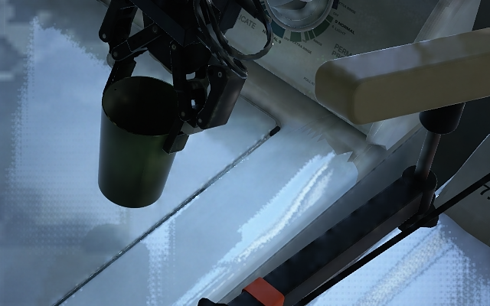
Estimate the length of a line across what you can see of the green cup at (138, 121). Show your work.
Actual size ≈ 11.6 cm
Edge pixels: (135, 208), (141, 75)
Size in the image = sqrt((141 - 135)^2 + (208 - 75)^2) = 133 px
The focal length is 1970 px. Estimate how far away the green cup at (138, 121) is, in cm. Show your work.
Distance = focal length * actual size / size in the image = 1970 * 11.6 / 133 = 171.8 cm
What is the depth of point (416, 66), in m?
1.20
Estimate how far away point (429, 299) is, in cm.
177.4
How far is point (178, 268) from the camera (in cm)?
175.5
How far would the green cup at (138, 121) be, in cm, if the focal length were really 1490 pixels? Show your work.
Distance = focal length * actual size / size in the image = 1490 * 11.6 / 133 = 130.0 cm
